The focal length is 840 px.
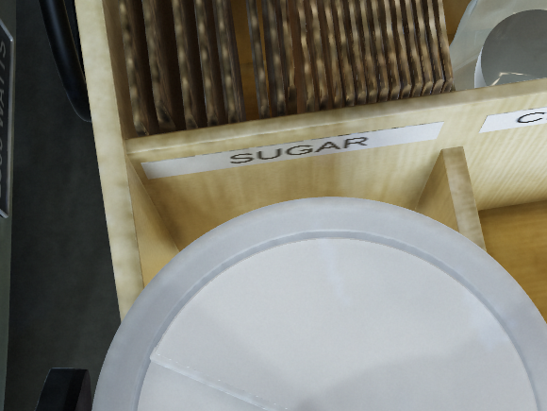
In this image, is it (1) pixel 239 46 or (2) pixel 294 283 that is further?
(1) pixel 239 46

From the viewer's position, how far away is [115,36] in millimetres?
236

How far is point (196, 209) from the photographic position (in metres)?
0.27

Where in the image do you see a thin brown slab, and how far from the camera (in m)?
[263,100], 0.218 m

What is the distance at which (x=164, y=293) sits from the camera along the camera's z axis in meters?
0.14

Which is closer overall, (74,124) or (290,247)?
(290,247)

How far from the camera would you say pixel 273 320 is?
13.6 centimetres

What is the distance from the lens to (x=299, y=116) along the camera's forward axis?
22.4cm

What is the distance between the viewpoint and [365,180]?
0.892ft

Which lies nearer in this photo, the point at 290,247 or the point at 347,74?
the point at 290,247

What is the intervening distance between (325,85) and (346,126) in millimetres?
14

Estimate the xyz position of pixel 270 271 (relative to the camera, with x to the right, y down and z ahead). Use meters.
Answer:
(-0.001, 0.011, 0.138)

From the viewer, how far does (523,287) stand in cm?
31.6

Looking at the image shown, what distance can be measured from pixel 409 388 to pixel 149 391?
0.04 meters

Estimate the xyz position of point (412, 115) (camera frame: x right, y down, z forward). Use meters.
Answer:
(0.037, -0.024, 0.226)

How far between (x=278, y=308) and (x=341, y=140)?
105 mm

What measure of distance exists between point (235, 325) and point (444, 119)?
0.387 ft

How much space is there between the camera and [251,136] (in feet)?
0.73
